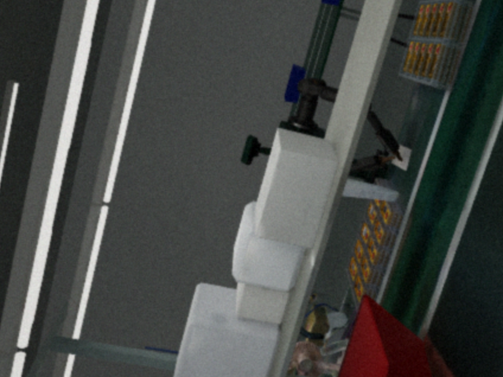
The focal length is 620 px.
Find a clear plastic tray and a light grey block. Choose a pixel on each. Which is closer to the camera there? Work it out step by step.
Clear plastic tray: pixel (368, 221), depth ≈ 287.9 cm
Light grey block: pixel (279, 210), depth ≈ 205.8 cm
Comparison: 205.8 < 287.9
Closer to the camera: light grey block
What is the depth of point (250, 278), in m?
2.20
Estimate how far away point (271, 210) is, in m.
2.05
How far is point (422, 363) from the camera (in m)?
1.98
